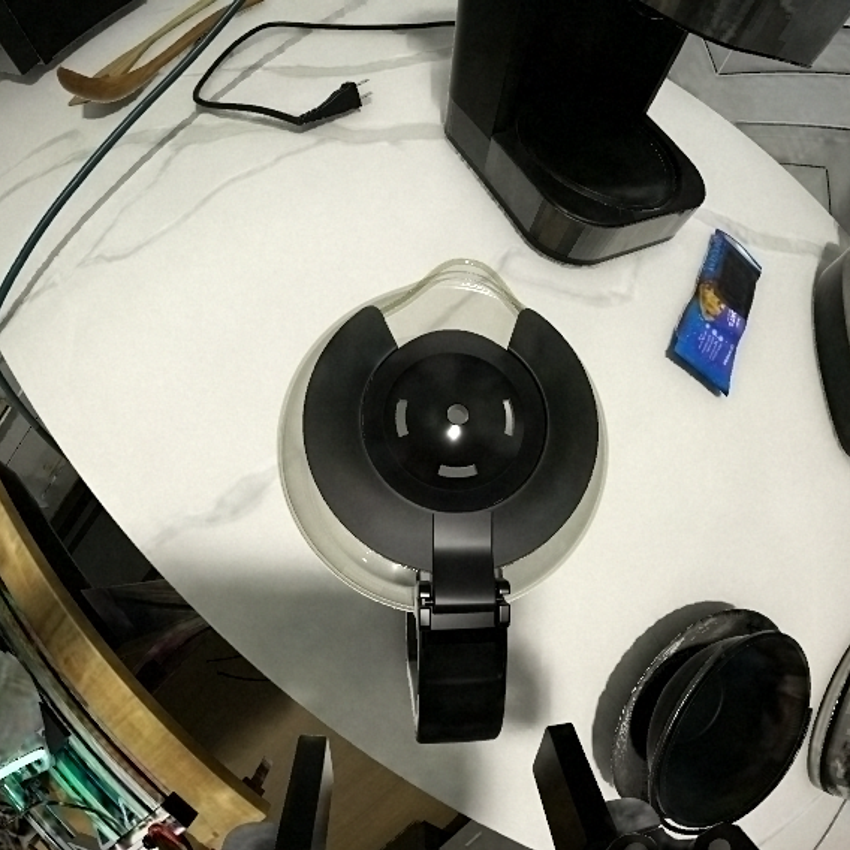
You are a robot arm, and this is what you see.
L/R offset from the fingertips to the black power cord @ (341, 96) ... left by 4.7 cm
side offset from the jaws to the black container @ (744, 726) ... right by 20.1 cm
the glass coffee pot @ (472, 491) distance (gripper tips) ... 7.3 cm
